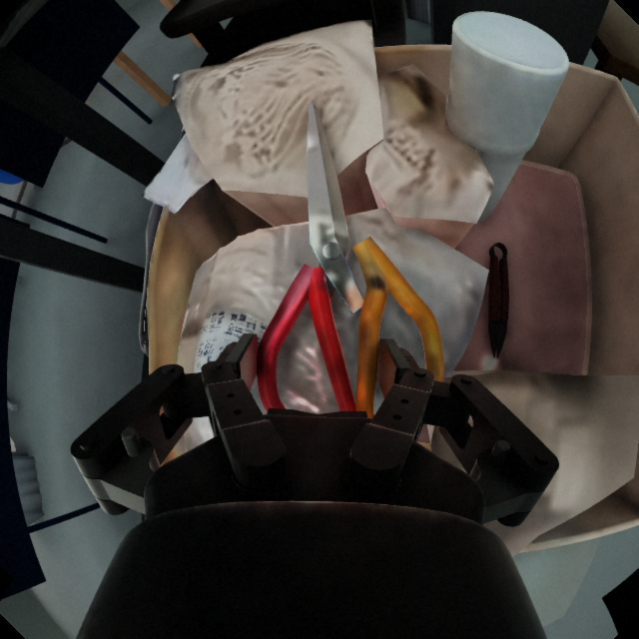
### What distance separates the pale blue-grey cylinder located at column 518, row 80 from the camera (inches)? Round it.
About 3in

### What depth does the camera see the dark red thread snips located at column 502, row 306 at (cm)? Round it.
About 23cm

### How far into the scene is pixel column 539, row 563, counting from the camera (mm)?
About 142mm

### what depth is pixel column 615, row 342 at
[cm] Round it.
About 18cm

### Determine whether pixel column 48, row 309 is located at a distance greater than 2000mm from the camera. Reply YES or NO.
NO

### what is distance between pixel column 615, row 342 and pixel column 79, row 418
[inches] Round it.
About 58in

